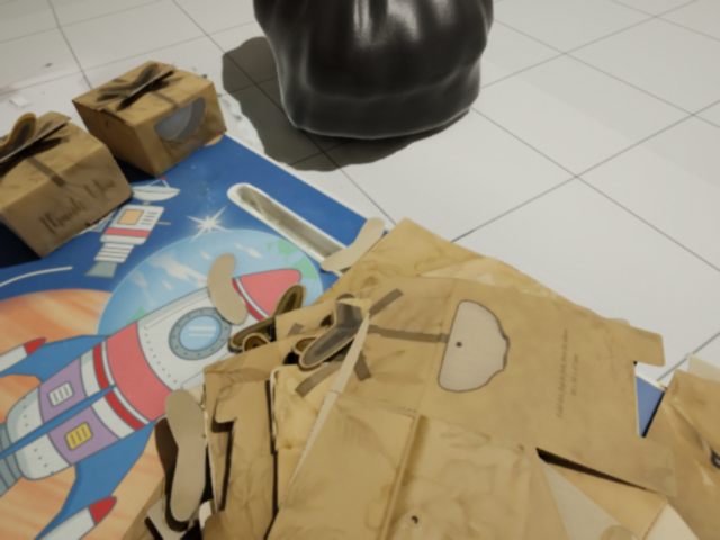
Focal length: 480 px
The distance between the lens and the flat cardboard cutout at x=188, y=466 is 22.1 cm.
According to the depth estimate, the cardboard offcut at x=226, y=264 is 32.9 cm from the camera.
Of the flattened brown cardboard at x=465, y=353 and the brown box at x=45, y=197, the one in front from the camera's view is the flattened brown cardboard.
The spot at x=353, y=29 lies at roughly 67.2 cm from the camera.
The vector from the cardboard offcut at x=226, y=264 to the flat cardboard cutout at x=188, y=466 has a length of 14.4 cm.
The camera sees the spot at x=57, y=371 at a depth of 28.3 cm.
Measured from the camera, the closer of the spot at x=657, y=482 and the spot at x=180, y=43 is the spot at x=657, y=482.
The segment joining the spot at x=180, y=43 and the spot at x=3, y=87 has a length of 40.3 cm.
